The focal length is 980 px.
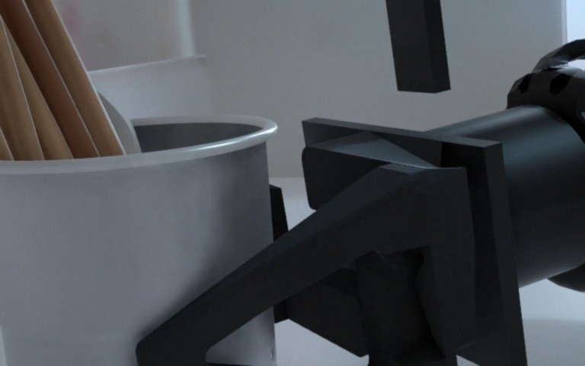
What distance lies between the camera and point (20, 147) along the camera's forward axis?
0.250 meters

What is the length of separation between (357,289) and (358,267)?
0.050 meters

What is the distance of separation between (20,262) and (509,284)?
0.413 ft

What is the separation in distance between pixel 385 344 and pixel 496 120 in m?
0.096

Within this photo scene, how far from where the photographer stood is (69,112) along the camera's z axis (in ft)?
0.870

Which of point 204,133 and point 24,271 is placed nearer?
point 24,271

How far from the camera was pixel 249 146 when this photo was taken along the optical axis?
238 mm

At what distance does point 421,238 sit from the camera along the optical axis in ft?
0.763

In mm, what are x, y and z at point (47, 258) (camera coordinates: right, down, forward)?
(-57, 18, 228)

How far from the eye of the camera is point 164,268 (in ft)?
0.750

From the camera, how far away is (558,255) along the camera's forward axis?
0.988 ft

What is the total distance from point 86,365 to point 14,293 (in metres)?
0.025

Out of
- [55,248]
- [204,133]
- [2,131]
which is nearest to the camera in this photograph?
[55,248]

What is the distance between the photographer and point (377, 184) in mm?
238

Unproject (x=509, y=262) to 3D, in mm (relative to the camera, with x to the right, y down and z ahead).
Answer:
(58, 21, 259)

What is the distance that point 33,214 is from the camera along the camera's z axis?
0.227 metres

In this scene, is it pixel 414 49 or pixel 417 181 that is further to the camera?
pixel 414 49

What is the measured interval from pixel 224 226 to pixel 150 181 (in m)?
0.023

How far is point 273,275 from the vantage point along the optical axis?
0.230 metres

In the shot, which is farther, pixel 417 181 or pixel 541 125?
pixel 541 125

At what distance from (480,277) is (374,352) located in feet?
0.126

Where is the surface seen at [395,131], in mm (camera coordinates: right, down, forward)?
(31, -15, 292)

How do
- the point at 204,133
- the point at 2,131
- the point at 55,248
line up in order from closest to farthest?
the point at 55,248 → the point at 2,131 → the point at 204,133
